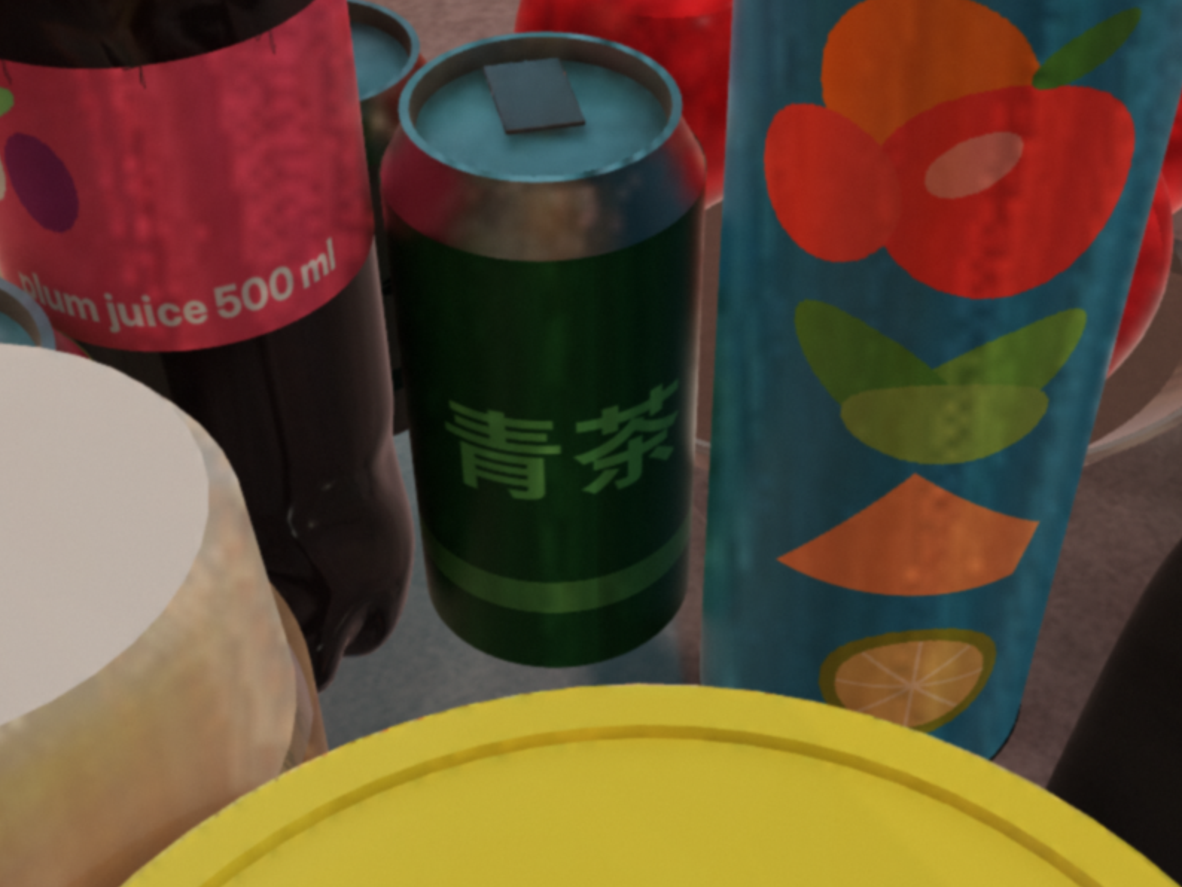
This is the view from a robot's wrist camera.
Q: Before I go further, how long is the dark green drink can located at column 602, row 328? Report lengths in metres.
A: Roughly 0.123 metres.
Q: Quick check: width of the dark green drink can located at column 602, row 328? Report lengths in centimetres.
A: Roughly 5.5 centimetres.
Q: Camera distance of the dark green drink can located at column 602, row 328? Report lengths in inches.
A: Roughly 11.7 inches.
